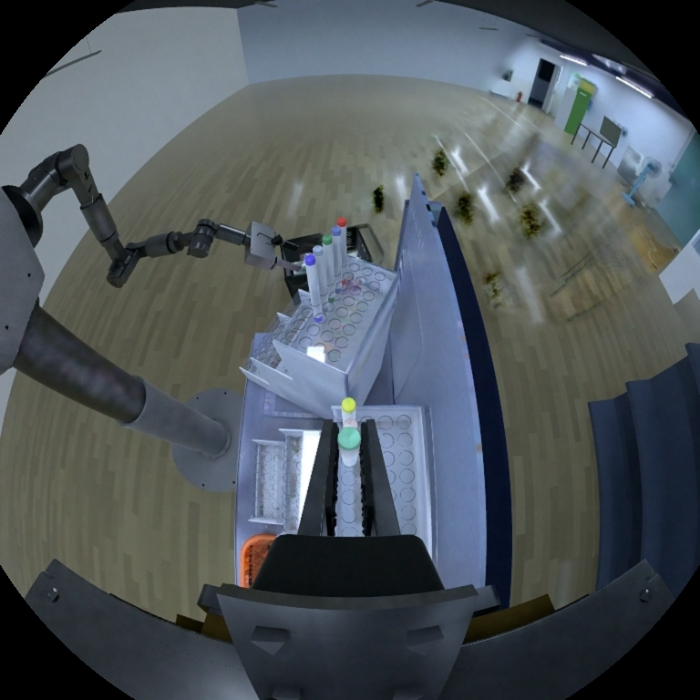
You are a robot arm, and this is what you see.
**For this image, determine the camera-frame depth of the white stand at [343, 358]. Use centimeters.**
Roughly 28.5 centimeters.

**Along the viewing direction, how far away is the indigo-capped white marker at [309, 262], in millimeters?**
It's 258 millimeters away.

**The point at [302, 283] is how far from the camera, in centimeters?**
Estimated at 166.3 centimeters.

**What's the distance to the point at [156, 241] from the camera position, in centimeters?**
Roughly 66.1 centimeters from the viewpoint.

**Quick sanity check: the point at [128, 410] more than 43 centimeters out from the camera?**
Yes

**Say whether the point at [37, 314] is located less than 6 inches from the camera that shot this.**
No

